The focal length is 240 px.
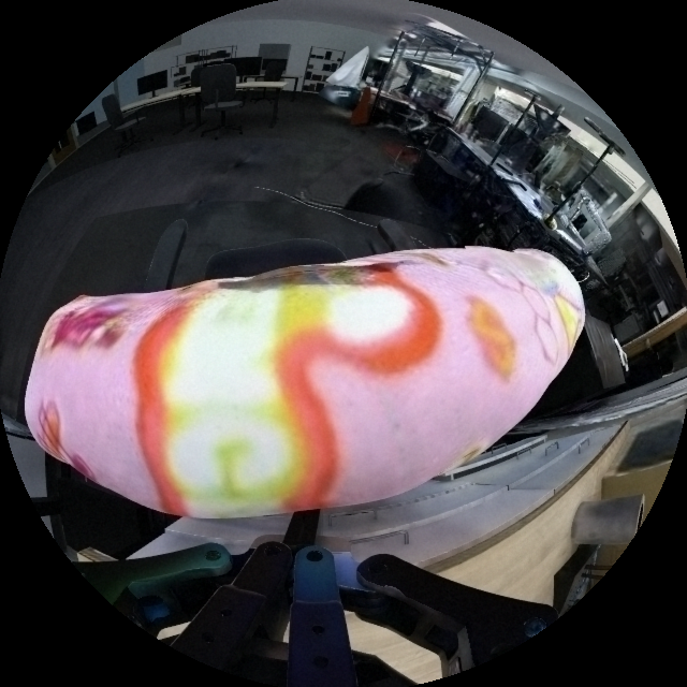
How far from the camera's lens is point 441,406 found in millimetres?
68

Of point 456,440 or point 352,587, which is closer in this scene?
point 352,587

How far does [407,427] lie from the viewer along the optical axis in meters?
0.064

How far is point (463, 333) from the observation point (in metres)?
0.079

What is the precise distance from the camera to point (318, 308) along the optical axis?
0.254 ft

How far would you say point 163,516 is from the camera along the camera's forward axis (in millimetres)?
612

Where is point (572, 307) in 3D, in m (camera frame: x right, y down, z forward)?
(0.175, -0.027, 0.123)

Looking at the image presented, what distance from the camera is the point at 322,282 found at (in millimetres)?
91

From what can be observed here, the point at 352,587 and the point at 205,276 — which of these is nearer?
the point at 352,587

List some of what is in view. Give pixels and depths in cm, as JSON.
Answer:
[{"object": "pink patterned towel", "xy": [444, 385], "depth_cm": 7.0}]

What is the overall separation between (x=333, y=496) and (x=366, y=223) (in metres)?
1.963

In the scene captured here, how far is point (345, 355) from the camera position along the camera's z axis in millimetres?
69

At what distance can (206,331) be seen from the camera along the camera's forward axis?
2.71 inches

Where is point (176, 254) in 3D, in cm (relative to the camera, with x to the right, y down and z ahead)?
(-38.1, -20.2, 43.2)

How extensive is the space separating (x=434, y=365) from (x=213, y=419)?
67mm

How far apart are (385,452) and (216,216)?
6.373ft

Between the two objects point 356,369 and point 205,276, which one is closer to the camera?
point 356,369

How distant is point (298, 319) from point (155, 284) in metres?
0.494
